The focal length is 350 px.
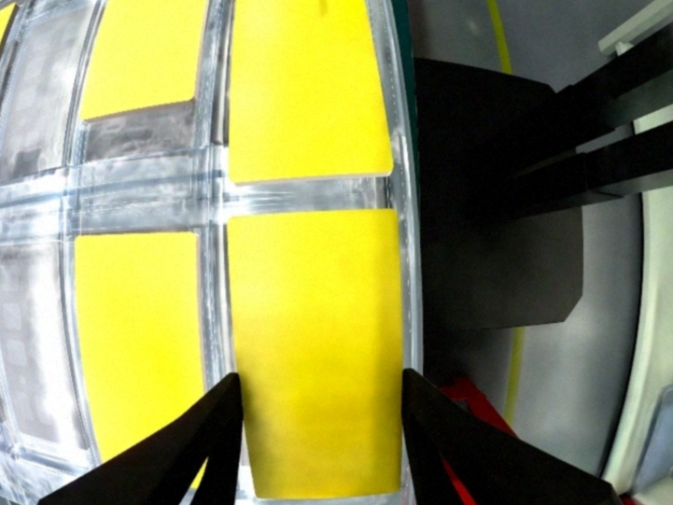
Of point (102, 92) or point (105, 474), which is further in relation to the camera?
point (102, 92)

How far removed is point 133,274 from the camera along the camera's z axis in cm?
11.1

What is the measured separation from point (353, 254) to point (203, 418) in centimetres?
6.4

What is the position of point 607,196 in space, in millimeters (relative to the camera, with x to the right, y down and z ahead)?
(351, -73, 353)

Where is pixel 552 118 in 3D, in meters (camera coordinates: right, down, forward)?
(0.299, -0.186, 0.394)

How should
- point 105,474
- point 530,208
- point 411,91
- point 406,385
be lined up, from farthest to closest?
1. point 530,208
2. point 411,91
3. point 406,385
4. point 105,474

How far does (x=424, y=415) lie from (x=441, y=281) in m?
0.629

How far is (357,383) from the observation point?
0.107m

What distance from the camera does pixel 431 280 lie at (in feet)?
2.235

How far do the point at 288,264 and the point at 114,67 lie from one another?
0.374ft

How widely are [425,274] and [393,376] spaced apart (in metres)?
0.594

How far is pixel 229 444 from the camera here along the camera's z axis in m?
0.089

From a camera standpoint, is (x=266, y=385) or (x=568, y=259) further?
(x=568, y=259)

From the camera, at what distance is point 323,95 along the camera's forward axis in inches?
4.43

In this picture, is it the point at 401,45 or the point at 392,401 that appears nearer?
the point at 392,401

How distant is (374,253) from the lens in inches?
4.24

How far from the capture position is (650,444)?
84.8 centimetres

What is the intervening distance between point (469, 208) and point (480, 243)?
0.077 meters

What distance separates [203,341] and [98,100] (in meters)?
0.108

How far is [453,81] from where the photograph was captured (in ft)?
2.283

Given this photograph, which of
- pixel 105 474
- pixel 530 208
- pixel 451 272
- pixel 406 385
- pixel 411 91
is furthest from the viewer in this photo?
pixel 451 272

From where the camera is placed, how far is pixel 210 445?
72 mm

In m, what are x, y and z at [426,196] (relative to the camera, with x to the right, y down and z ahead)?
(0.181, -0.113, 0.684)
